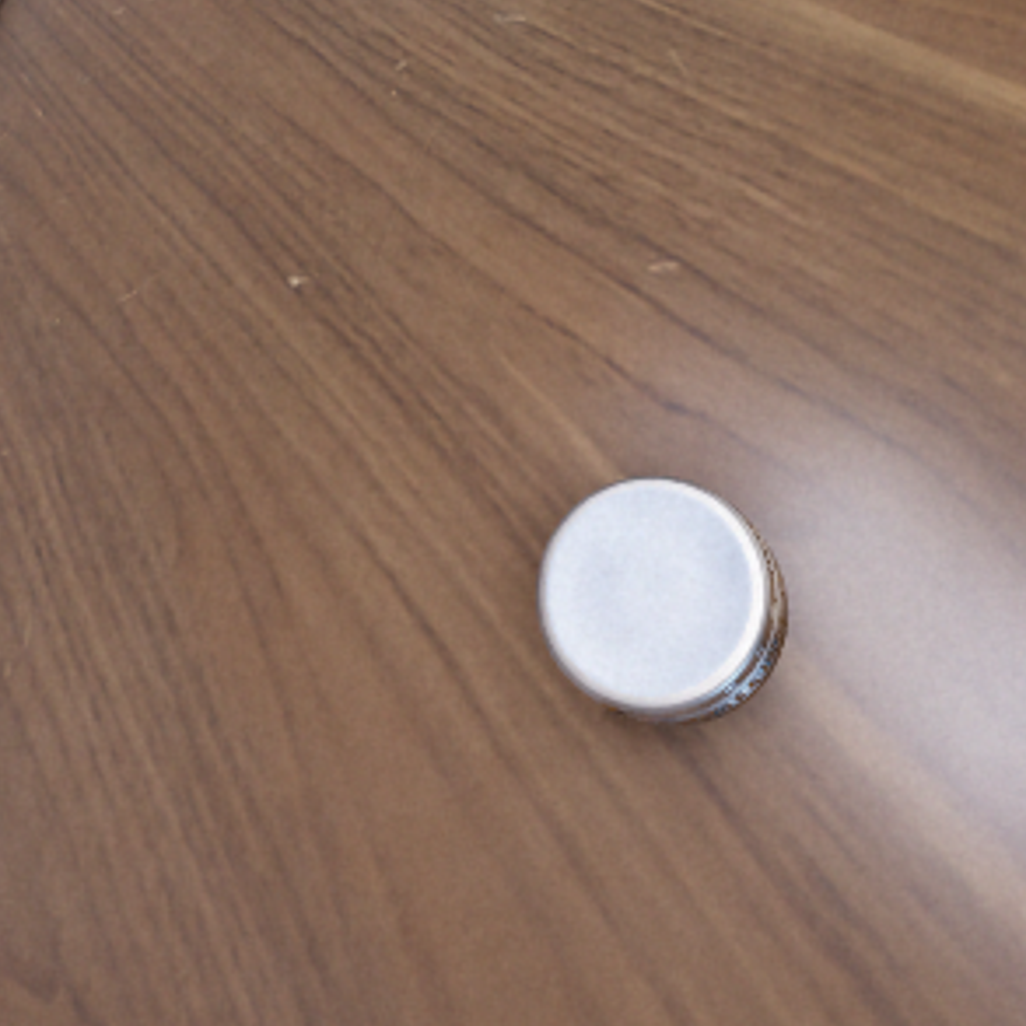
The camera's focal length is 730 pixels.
- the silver bottle cap grasp width: 39 mm.
